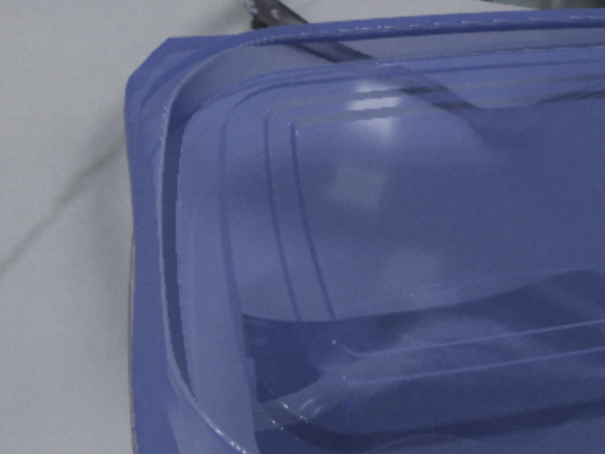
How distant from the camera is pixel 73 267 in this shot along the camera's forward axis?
18.6cm

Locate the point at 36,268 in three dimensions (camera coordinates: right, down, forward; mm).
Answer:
(-80, 12, 186)

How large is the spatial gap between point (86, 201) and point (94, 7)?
142 mm

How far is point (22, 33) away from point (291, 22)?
12.6 centimetres

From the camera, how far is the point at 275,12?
0.276 meters

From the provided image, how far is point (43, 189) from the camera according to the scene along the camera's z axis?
21.0cm

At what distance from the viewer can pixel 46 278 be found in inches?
7.23

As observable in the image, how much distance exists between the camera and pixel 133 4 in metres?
0.301

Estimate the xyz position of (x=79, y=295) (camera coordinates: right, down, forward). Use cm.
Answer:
(-6.5, 2.0, 17.9)

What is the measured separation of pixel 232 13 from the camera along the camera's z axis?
0.958 feet

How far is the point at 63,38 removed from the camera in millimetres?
279

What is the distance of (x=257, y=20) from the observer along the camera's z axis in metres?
0.274

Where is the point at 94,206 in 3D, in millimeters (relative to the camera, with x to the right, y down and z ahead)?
(-69, -7, 204)

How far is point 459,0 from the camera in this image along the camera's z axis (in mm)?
297
